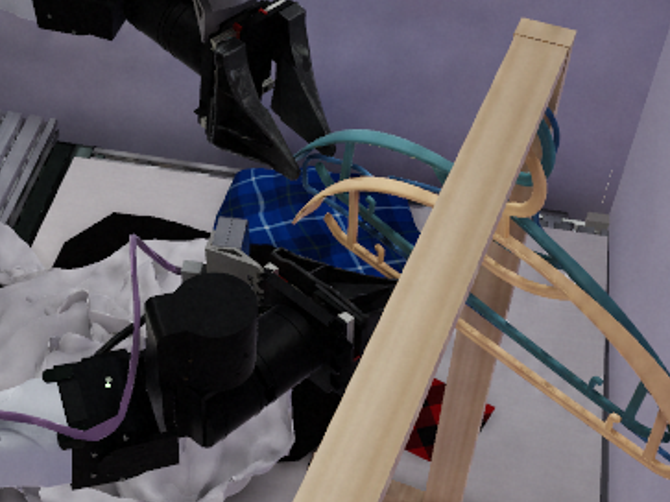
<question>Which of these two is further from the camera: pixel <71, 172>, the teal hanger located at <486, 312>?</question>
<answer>pixel <71, 172></answer>
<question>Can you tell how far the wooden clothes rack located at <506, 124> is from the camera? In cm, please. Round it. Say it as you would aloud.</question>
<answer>sixty-eight centimetres</answer>
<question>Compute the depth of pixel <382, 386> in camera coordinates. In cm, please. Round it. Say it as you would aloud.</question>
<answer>fifty-five centimetres</answer>
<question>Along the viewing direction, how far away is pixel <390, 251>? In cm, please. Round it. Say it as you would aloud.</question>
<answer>one hundred thirty-seven centimetres</answer>
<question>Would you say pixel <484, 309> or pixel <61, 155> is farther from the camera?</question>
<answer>pixel <61, 155></answer>
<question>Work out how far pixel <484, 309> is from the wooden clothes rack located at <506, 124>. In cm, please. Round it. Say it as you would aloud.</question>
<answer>twenty-two centimetres</answer>
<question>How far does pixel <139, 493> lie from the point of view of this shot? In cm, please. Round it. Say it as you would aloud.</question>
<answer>one hundred twelve centimetres</answer>
